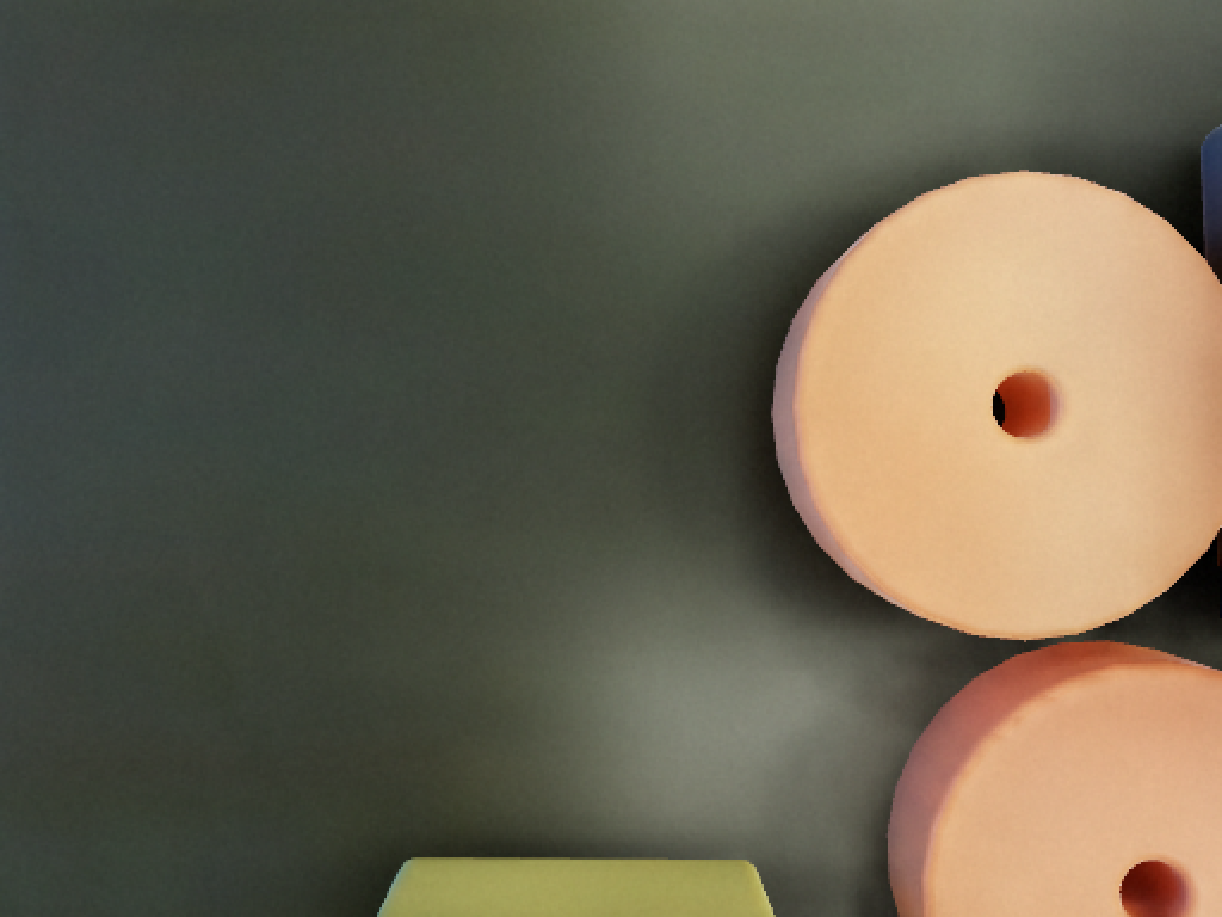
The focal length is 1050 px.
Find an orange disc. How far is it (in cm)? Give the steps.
Location: (1146, 462)
Edges: (996, 174), (996, 637)
Span in the image = 637 − 174 = 463 px
Actual span ≈ 3.6 cm
Distance from the camera = focal length × actual span / span in the image = 1050 × 3.6 / 463 = 8.2 cm
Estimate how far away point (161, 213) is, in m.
0.091
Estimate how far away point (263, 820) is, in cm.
9.1
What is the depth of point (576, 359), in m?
0.091
